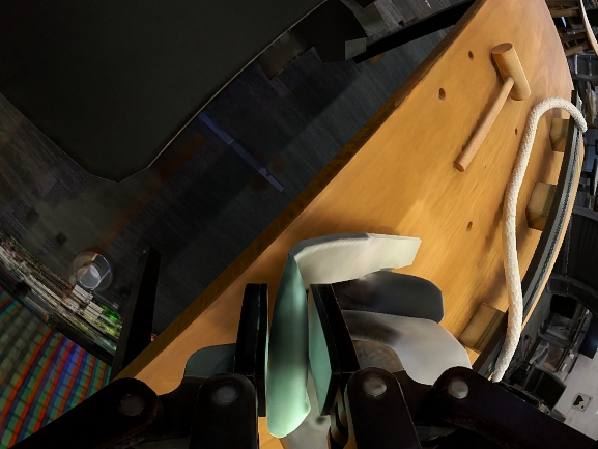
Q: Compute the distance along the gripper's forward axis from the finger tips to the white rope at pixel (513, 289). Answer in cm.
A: 8.5
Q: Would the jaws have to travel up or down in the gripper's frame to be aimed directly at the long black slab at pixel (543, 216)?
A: down
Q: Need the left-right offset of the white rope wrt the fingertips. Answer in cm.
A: right: 24.4
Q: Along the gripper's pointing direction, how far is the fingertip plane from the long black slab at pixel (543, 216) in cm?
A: 15.7
